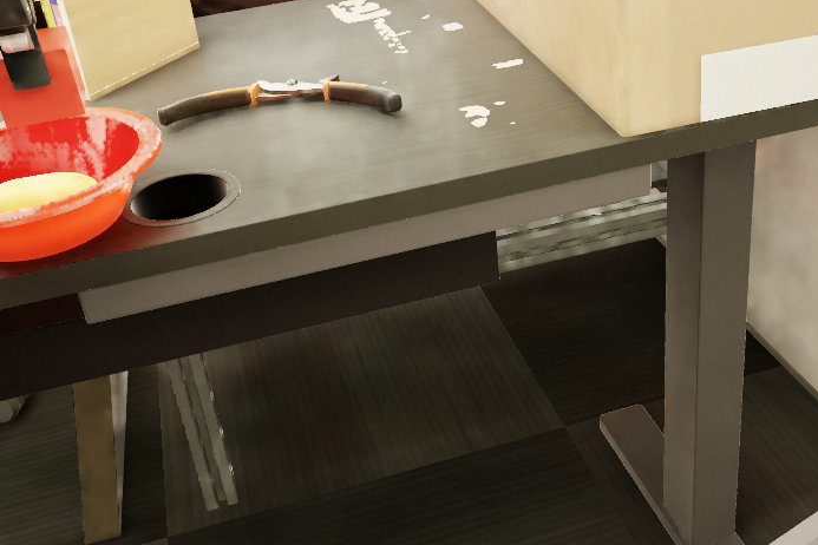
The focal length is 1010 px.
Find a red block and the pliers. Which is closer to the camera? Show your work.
Red block: at (48, 100), depth ≈ 62.2 cm
Pliers: at (358, 96), depth ≈ 82.6 cm
Compare the depths: 62.2 < 82.6
Answer: red block
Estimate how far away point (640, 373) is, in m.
1.633
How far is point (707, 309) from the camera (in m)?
1.105
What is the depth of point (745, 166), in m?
1.033
